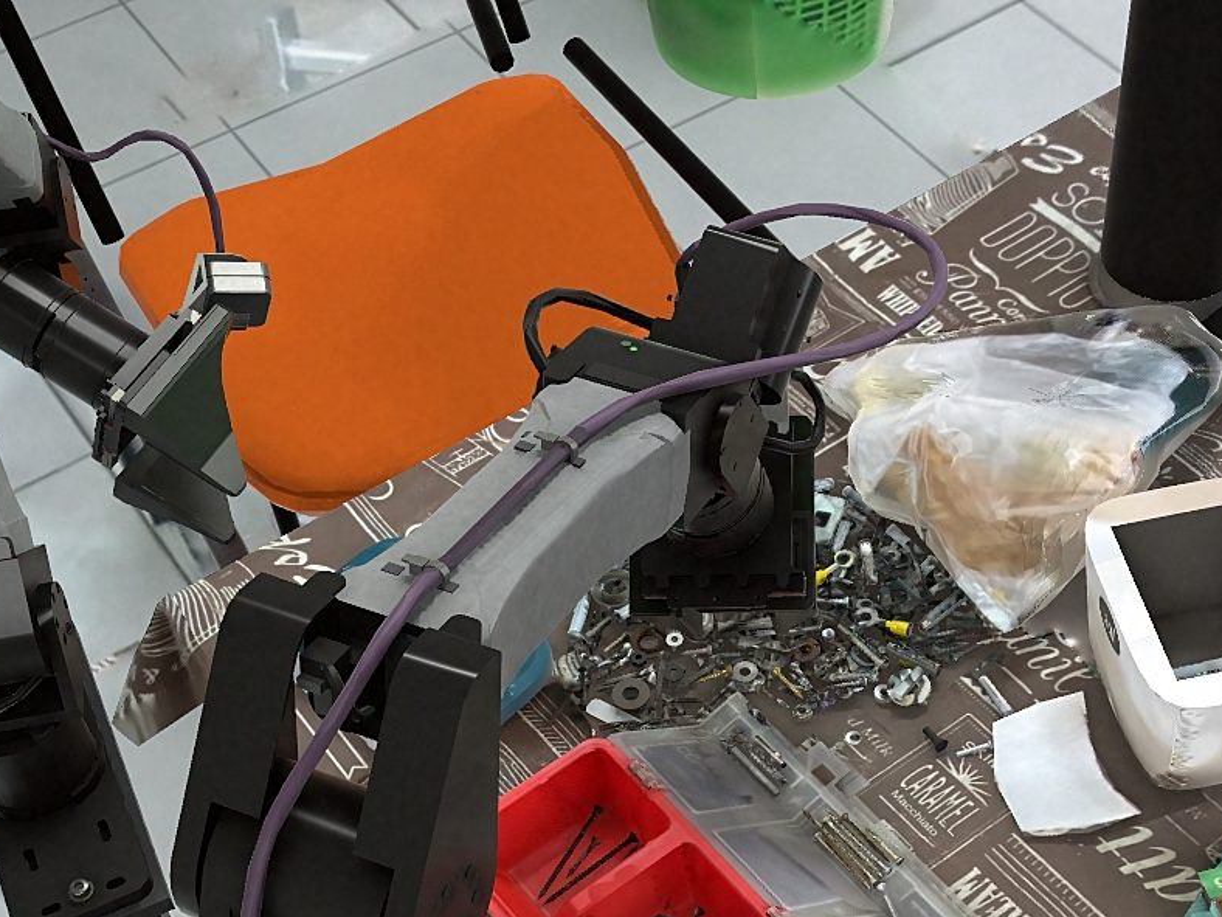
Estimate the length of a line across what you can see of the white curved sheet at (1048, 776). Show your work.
Physical size ≈ 5.8 cm
Endpoints: (1005, 798), (1096, 753)
Apparent size = √((1096 - 1005)² + (798 - 753)²) = 102 px
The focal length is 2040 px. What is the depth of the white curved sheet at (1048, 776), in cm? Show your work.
Depth = focal length · physical size / apparent size = 2040 · 5.8 / 102 = 116.0 cm
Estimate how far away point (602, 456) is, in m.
0.768
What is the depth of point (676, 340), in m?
0.890
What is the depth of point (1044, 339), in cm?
125.4
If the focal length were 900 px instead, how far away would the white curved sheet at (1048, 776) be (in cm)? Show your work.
Depth = focal length · physical size / apparent size = 900 · 5.8 / 102 = 51.2 cm
